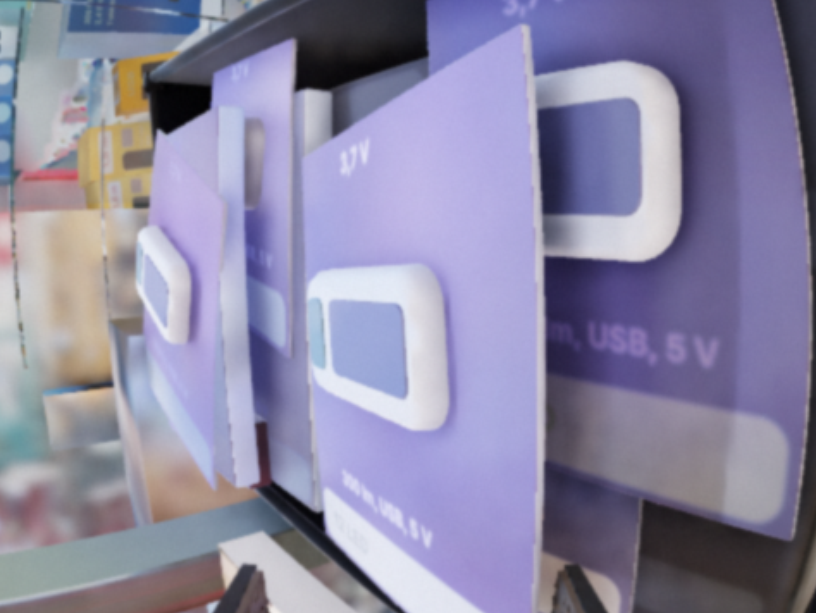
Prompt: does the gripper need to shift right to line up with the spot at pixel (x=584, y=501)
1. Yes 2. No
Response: 1.

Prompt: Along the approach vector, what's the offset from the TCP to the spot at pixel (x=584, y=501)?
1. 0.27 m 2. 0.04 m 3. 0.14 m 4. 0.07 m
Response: 2.

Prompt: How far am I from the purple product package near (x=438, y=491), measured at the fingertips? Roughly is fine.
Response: 0.04 m.

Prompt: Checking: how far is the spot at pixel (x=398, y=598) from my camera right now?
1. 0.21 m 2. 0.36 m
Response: 1.

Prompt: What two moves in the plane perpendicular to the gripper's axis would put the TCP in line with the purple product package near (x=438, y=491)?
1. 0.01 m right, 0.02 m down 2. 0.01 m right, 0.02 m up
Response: 2.

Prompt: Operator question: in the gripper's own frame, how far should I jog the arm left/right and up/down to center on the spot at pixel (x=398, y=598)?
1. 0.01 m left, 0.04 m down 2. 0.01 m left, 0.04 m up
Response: 1.

